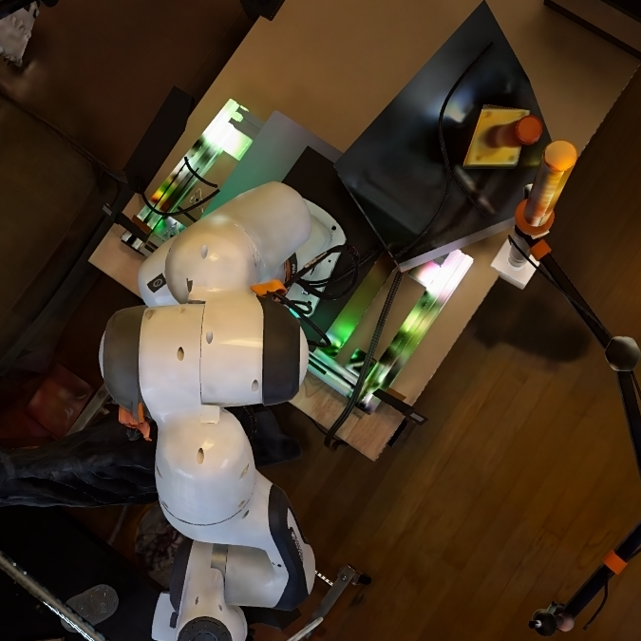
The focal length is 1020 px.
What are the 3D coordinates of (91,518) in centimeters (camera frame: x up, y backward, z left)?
(-47.7, -251.9, 55.2)

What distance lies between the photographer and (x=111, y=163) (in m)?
2.141

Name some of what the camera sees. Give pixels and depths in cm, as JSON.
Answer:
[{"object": "clothes rack", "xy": [16, 573], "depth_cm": 163.7}, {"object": "reddish-brown package", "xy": [60, 392], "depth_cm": 252.0}]

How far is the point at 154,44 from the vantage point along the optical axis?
213.9 centimetres

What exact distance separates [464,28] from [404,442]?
111.8 cm

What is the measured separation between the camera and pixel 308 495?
2456 mm

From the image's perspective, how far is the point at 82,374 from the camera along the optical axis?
8.387 feet

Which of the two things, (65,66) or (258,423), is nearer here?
(65,66)

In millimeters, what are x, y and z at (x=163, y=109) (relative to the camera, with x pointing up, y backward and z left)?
(379, -1827, 282)

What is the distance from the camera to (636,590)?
2.338 meters

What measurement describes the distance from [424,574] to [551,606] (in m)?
1.236

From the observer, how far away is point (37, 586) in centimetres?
163.2

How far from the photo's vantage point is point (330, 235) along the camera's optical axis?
1.707 meters

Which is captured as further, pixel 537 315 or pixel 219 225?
pixel 537 315

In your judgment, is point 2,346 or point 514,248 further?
point 2,346

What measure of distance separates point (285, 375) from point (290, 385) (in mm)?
14

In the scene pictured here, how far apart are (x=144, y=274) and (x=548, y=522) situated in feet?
4.494

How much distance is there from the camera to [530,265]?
171.6cm
